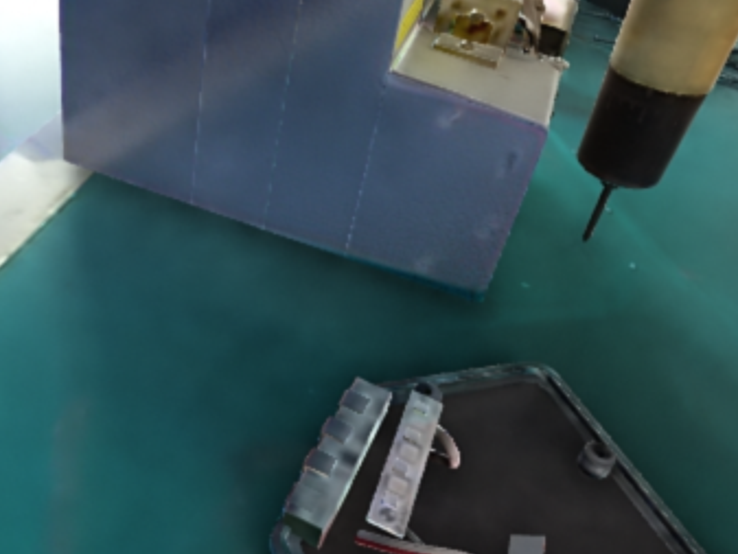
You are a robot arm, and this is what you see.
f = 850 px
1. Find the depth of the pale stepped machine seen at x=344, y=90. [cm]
The pale stepped machine seen at x=344, y=90 sits about 29.2 centimetres away.
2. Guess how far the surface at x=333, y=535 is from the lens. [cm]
The surface at x=333, y=535 sits about 24.2 centimetres away.
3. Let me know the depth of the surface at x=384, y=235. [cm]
Approximately 32.4 centimetres.
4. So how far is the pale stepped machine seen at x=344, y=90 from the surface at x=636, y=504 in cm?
They're about 16.1 centimetres apart.
